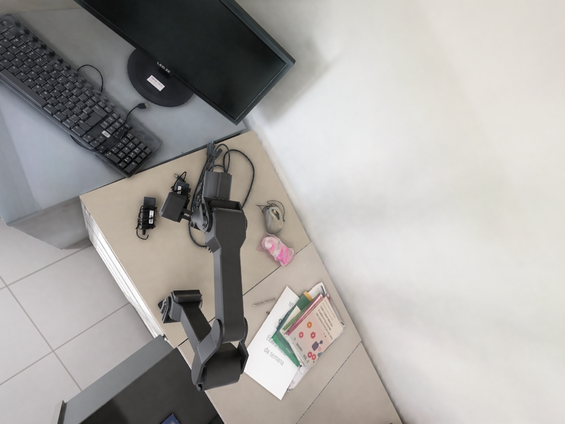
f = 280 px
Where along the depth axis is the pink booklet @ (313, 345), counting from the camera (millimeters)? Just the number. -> 1005
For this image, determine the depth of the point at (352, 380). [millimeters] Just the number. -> 1127
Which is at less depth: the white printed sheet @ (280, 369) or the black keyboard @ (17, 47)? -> black keyboard
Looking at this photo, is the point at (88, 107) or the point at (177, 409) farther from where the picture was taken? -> point at (177, 409)
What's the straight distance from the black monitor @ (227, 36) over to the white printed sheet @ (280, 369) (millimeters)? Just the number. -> 997
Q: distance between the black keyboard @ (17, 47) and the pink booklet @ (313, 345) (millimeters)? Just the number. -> 1194
